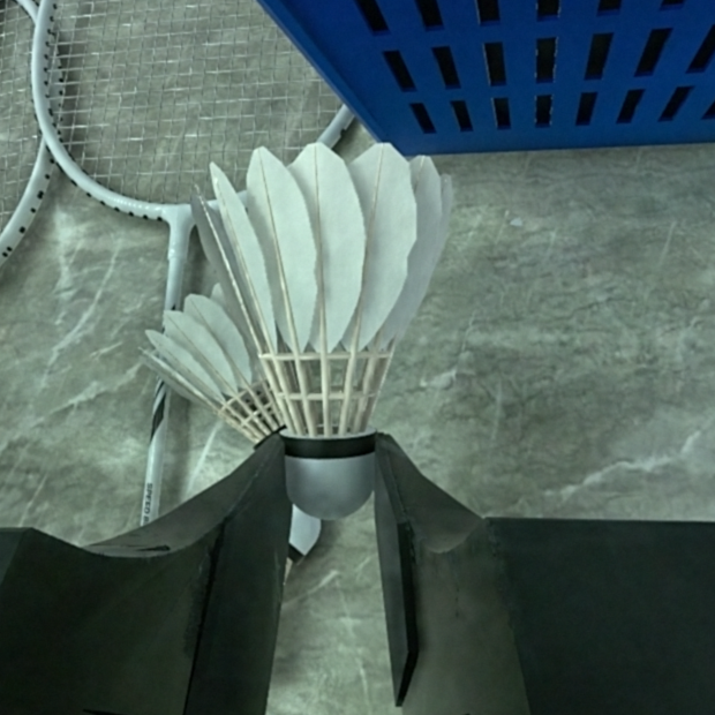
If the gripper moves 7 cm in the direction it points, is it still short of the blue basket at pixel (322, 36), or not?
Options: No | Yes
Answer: Yes
